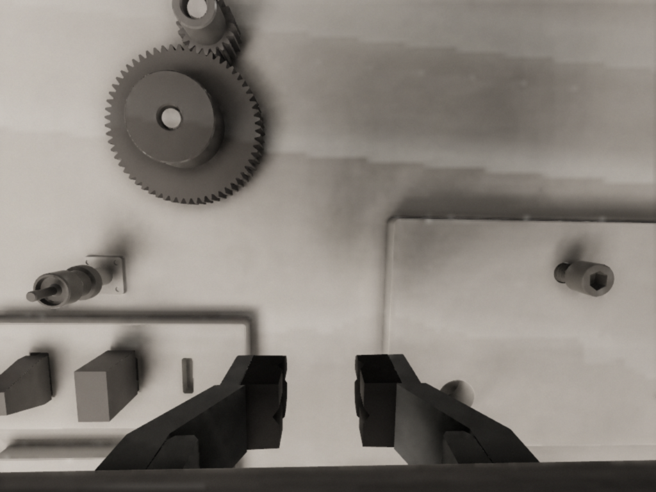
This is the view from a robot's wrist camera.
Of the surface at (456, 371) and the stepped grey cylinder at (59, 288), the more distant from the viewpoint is the surface at (456, 371).
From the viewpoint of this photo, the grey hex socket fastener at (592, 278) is 11cm away.
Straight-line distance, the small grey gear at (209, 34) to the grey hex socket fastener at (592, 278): 18cm.
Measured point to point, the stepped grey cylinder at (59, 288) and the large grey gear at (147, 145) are 6cm apart.
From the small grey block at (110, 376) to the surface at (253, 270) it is 7cm.
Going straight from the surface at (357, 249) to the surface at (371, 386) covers 7cm.
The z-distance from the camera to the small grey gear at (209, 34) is 10cm.
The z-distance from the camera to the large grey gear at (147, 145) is 10cm.
